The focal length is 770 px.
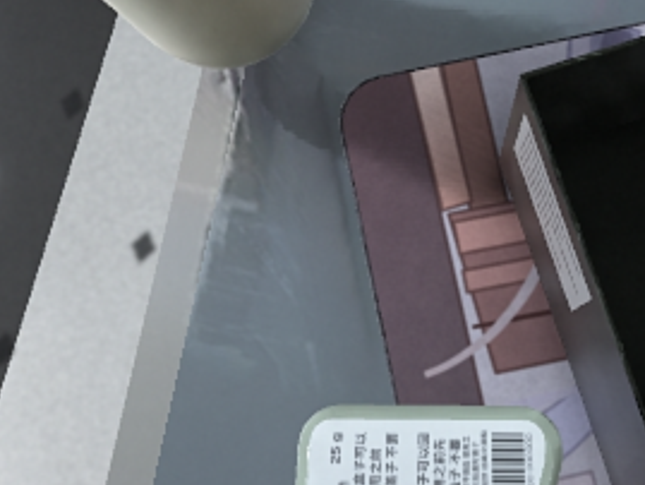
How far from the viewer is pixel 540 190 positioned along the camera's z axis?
0.203 metres

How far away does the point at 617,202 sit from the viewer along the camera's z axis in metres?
0.246

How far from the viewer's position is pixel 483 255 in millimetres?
252

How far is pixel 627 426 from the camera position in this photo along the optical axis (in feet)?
0.608

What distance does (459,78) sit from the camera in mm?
265

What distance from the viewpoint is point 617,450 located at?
8.10 inches

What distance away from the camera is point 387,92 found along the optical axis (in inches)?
10.53

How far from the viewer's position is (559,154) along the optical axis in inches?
9.92

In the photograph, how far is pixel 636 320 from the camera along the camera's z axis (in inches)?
9.36
